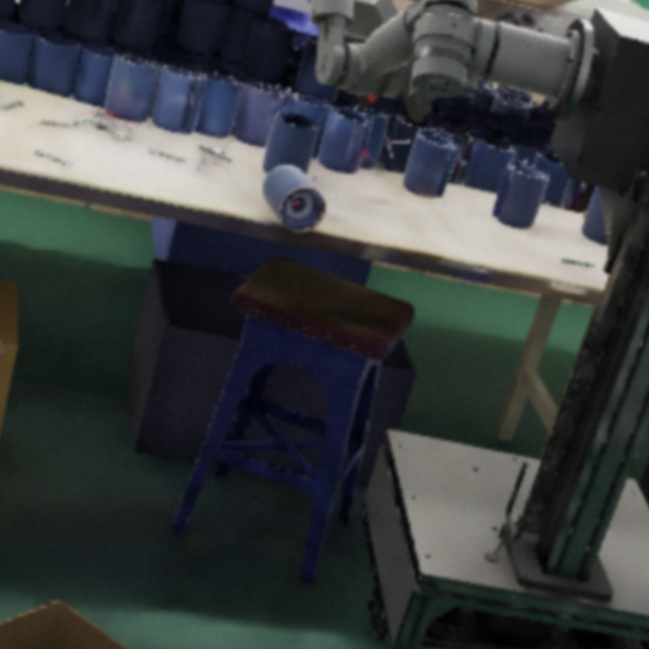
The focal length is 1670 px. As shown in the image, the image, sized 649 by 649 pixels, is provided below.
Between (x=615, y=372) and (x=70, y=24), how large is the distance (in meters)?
1.425

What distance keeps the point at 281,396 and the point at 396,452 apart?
0.639 m

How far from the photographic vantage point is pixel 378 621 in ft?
10.492

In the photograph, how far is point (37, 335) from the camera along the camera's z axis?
4083mm

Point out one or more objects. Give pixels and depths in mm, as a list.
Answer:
- blue stool [357,315]: 3266 mm
- blue cylinder [215,105]: 3384 mm

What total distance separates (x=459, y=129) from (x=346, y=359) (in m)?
0.695

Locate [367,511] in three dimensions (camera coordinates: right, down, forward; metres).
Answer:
(0.082, 0.354, 3.151)

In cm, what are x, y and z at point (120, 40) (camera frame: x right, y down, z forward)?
(-41.1, -57.3, 346.8)

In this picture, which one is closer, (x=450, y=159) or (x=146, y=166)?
(x=146, y=166)

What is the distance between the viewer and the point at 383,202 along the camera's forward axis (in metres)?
3.323

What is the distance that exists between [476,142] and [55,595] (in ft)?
4.412

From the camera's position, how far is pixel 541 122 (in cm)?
391.3

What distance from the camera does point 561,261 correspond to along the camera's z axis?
10.809 ft

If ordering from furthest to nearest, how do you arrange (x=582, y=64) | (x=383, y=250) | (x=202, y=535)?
(x=202, y=535) → (x=383, y=250) → (x=582, y=64)

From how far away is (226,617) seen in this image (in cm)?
316.4

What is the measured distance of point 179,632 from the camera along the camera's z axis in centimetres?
307.7

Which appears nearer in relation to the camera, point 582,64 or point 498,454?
point 582,64

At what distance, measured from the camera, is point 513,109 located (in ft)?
12.806
